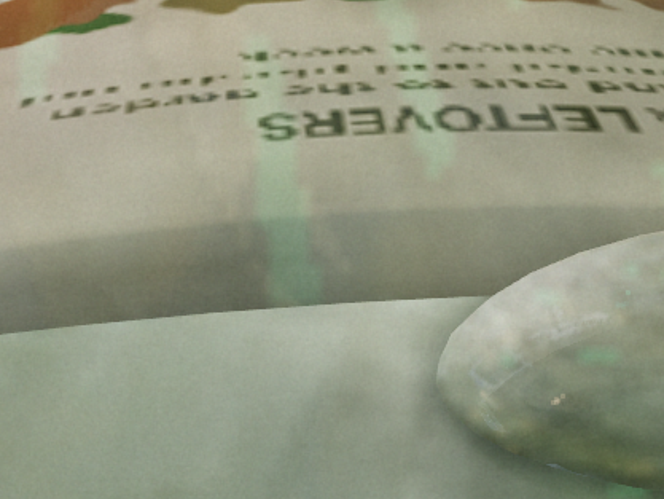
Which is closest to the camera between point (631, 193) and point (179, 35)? Point (631, 193) is the nearer one.
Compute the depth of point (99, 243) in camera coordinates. 8.8 cm, roughly.
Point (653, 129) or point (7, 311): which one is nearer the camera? Point (7, 311) is closer.
